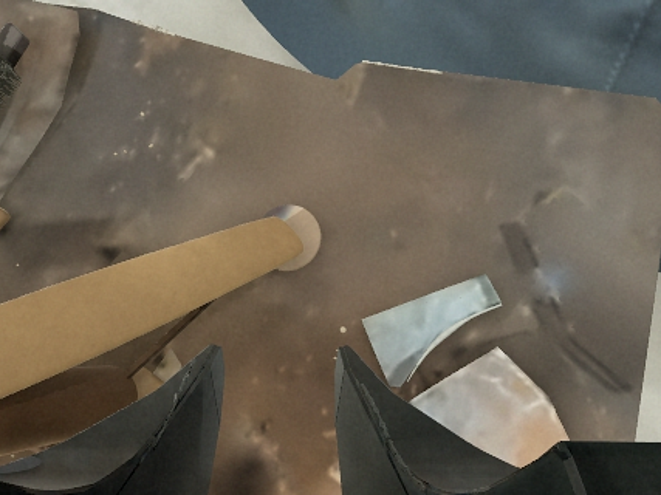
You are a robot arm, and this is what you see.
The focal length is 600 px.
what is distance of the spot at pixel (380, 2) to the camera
About 67.1 centimetres.
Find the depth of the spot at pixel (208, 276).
About 29.6 centimetres.
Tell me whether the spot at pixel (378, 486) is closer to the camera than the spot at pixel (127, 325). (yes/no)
Yes.
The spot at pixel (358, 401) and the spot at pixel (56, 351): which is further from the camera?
The spot at pixel (56, 351).
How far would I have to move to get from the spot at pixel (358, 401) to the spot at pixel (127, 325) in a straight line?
About 16.9 centimetres.
